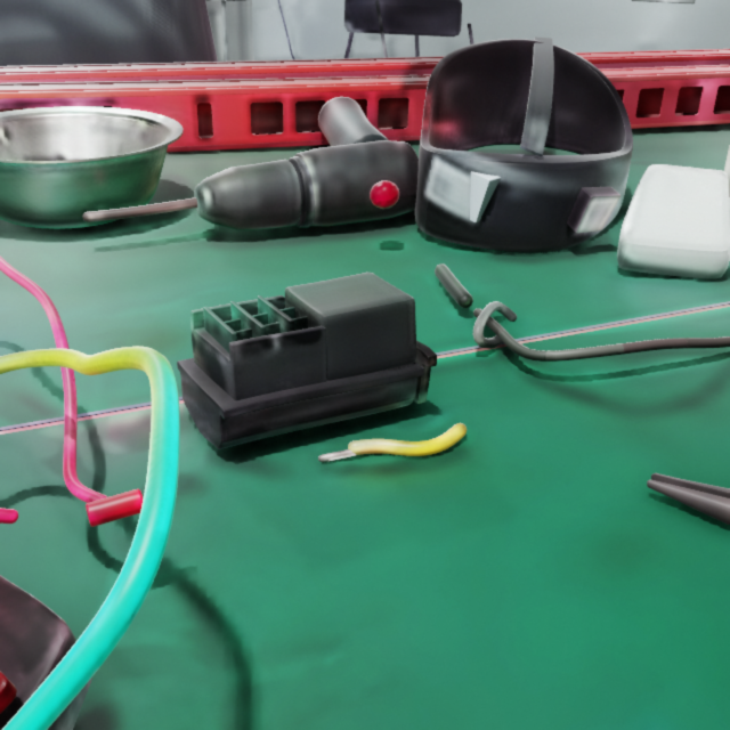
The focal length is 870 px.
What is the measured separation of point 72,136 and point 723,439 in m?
0.50

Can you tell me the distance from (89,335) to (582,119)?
1.461 feet

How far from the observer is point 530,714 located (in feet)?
0.79

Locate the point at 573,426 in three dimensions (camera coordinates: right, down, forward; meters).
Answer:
(0.090, 0.026, 0.375)

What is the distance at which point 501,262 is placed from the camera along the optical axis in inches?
21.41

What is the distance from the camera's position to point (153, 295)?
0.49 m

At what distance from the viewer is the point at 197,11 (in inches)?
58.07

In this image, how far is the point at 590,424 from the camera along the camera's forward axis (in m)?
0.38

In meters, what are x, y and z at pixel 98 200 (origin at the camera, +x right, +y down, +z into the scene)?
(-0.170, -0.105, 0.554)

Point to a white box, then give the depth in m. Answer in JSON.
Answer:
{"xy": [694, 244], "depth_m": 0.516}

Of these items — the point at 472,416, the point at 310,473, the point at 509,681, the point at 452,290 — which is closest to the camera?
the point at 509,681

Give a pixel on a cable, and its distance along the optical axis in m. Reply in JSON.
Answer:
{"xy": [537, 354], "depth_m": 0.405}

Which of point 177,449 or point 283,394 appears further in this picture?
point 283,394

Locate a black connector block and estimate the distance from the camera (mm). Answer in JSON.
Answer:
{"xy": [268, 342], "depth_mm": 330}

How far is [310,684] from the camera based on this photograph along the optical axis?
9.76 inches

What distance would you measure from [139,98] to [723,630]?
0.62 meters

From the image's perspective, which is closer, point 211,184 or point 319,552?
point 319,552

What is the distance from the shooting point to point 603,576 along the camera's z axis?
0.954 ft

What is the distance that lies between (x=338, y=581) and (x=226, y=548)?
0.04 m

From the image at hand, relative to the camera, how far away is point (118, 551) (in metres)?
0.30
